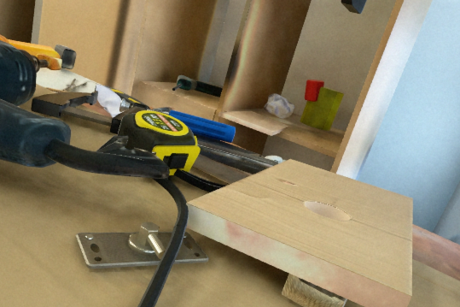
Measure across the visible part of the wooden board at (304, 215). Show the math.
Actual size ≈ 14.4 cm
Opposite edges: (232, 183), (412, 262)
Apparent size = √((412 - 232)² + (262 - 183)²) = 197 px
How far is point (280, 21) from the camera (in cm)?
145.3
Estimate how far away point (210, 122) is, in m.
0.573
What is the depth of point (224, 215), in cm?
26.3
